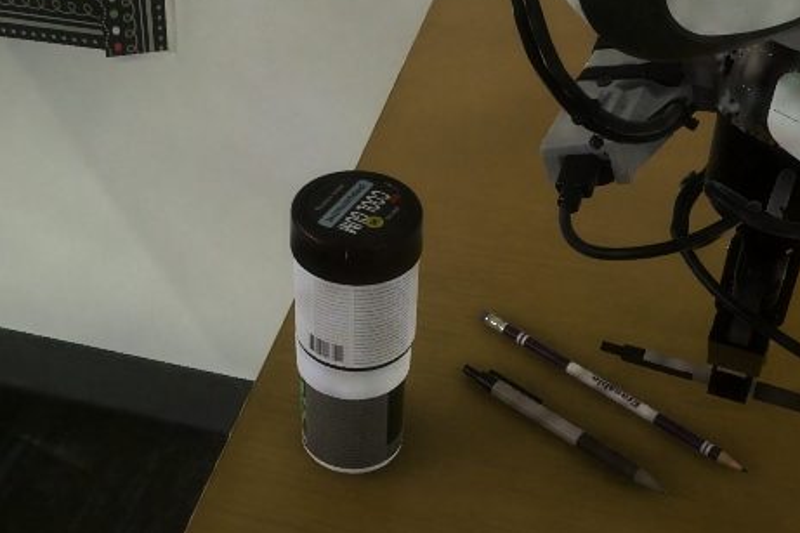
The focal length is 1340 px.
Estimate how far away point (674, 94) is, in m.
0.583
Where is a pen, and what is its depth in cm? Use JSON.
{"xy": [781, 396], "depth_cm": 70.5}
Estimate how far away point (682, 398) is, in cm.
78.4
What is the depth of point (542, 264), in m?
0.873
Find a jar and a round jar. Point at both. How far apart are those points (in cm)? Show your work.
Jar: at (358, 322), depth ≈ 64.8 cm
Round jar: at (334, 433), depth ≈ 71.0 cm
Gap in the image plane ≈ 5.9 cm
Depth gap = 71.0 - 64.8 = 6.2 cm
Total distance = √(gap in the image plane² + depth gap²) = √(5.9² + 6.2²) = 8.6 cm
